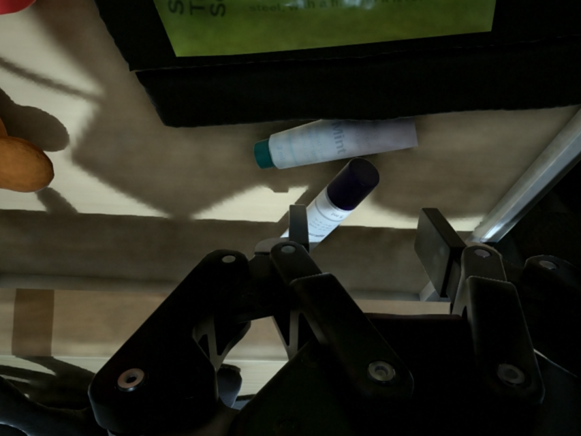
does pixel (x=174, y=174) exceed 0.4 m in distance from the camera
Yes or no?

no

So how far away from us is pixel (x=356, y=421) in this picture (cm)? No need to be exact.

Estimated at 7 cm.

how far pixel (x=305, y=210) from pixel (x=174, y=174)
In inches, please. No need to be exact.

~3 in

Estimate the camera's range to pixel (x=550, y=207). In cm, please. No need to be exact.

Maybe 119 cm.

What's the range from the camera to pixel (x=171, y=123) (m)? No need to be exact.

The depth is 0.15 m.

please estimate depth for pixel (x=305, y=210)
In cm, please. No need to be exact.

I'd say 16 cm.

